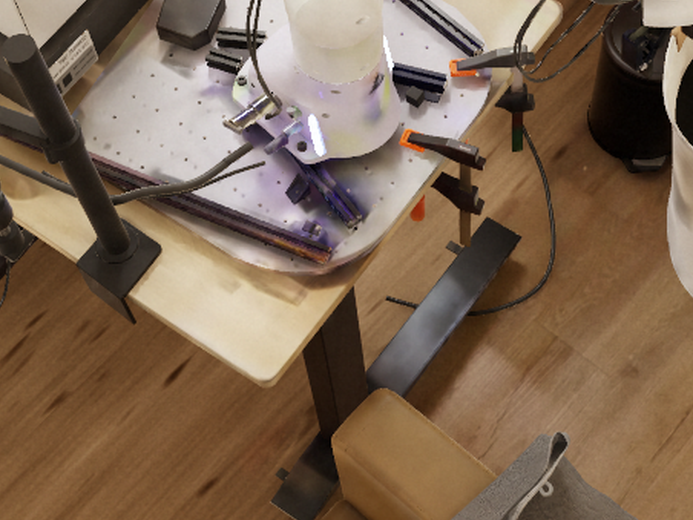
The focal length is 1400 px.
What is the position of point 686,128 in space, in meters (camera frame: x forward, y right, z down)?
(1.959, 0.479, -0.186)

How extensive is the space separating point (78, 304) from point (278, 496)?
57.2 cm

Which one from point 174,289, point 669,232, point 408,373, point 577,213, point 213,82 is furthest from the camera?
point 577,213

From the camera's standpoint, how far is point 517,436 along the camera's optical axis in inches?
97.91

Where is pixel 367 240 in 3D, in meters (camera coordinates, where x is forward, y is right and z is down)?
(1.764, 0.026, -0.025)

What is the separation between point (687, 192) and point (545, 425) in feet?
2.145

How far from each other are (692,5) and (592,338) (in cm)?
103.0

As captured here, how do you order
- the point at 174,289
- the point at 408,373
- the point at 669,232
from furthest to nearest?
the point at 408,373 → the point at 669,232 → the point at 174,289

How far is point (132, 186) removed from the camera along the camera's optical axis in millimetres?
1804

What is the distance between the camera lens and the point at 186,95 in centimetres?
188.0

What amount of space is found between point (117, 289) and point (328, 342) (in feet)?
1.192

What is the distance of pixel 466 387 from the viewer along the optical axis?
8.320ft

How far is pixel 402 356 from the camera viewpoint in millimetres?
2478

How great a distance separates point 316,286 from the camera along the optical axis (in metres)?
1.756

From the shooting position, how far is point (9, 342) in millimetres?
2637

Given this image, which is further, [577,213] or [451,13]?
[577,213]

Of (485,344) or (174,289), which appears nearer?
(174,289)

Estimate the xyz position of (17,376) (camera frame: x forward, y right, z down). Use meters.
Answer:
(2.604, -0.605, 0.215)

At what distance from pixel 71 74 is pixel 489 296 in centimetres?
101.8

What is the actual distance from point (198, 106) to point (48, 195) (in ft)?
0.749

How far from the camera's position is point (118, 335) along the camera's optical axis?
2629 mm

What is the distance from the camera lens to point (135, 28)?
1.936 m

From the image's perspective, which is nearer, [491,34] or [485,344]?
[491,34]
